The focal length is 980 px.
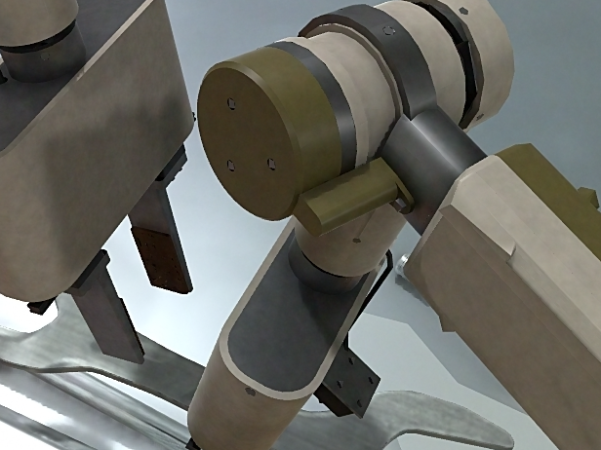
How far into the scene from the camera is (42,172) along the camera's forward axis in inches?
16.37

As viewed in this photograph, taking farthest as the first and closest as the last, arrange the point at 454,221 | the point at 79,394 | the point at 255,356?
the point at 79,394
the point at 255,356
the point at 454,221

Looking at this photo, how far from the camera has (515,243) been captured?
272 mm

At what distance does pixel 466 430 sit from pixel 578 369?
1.099 ft

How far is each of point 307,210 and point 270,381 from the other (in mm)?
139

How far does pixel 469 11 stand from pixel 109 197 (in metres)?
0.210

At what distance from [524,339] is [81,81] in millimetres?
239

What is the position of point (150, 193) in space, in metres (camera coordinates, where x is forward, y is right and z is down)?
(0.523, -0.080, -0.017)

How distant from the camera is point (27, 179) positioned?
0.408 meters

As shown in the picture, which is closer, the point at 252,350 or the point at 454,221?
the point at 454,221

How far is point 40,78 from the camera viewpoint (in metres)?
0.428

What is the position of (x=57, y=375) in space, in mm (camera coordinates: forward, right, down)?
(684, -172, 106)

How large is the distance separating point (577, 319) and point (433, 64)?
0.312 feet

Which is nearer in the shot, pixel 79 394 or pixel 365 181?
pixel 365 181

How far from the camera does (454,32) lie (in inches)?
12.67

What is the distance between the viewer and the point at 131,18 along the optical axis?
1.501 feet

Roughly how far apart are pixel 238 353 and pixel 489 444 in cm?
23.8

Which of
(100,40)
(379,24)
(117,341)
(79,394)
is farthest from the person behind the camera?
(79,394)

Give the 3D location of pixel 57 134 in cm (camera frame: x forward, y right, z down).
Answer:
(42.0, -10.4, -3.8)

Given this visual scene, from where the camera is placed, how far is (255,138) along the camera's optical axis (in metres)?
0.293

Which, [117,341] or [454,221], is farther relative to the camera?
[117,341]

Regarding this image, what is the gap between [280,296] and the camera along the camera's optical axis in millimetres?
432

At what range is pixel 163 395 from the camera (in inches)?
22.74
